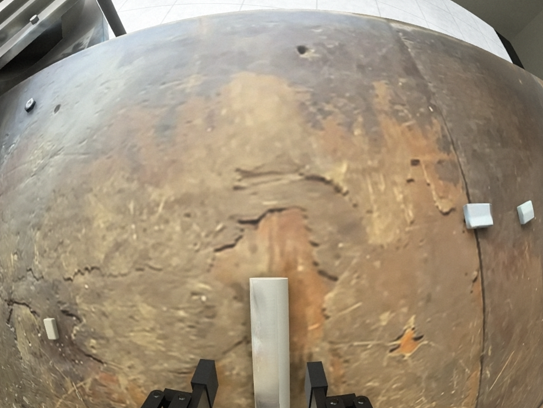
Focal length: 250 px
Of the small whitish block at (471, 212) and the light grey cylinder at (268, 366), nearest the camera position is the light grey cylinder.
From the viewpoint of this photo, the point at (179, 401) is 6.7 centimetres away.
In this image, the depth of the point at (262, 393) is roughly 9.5 centimetres.
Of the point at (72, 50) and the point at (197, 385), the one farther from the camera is the point at (72, 50).
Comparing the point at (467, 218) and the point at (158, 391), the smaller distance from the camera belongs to the point at (158, 391).
